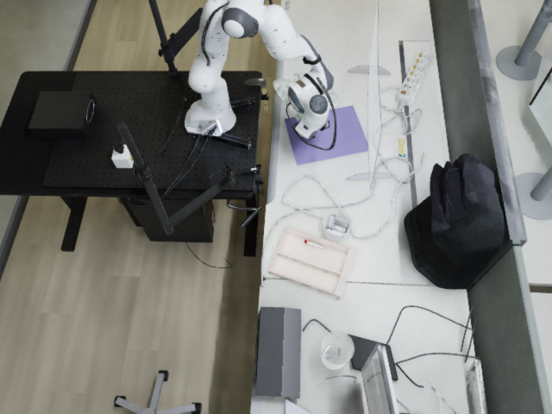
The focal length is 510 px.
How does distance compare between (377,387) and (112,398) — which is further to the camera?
(112,398)

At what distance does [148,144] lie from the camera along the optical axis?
7.180 ft

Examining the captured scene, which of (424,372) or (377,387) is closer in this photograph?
(377,387)

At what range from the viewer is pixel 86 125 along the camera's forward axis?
2.200 m

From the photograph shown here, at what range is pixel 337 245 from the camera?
196.2 cm

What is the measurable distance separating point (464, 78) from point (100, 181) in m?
1.541

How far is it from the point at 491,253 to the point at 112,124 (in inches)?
64.13

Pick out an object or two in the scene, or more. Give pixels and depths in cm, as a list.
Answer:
- dark flat box [283,382]: 169.4 cm
- white power strip [407,98]: 227.9 cm
- clear partition [372,100]: 209.1 cm
- monitor [378,361]: 136.3 cm
- wooden tray [285,264]: 195.5 cm

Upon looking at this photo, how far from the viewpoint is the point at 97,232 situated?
9.388 ft

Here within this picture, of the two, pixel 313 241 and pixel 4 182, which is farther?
pixel 4 182

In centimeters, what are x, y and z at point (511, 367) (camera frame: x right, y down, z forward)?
(68.8, 47.1, 150.8)

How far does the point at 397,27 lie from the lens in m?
2.556

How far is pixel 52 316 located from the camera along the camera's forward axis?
2.627 meters

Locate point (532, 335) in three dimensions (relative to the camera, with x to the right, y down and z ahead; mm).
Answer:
(698, 349, 1404)

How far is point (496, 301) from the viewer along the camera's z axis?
1.634 m

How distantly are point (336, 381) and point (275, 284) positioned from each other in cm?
41.1

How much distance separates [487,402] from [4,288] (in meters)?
2.412

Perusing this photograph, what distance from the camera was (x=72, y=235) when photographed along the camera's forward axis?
278.9 centimetres
